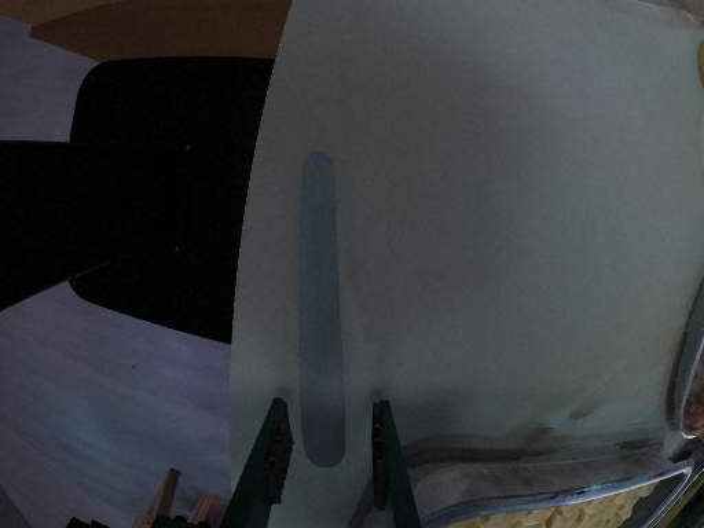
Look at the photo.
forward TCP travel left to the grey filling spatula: 12mm
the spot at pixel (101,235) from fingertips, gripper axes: Left: 266mm / up: 65mm / forward: 167mm
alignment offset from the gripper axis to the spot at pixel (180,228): Left: 258mm / up: 43mm
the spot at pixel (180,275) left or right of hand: Left
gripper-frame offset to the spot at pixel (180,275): Left: 274mm / down: 37mm / forward: 355mm
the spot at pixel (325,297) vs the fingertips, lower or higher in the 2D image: Higher
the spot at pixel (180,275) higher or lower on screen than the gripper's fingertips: Higher
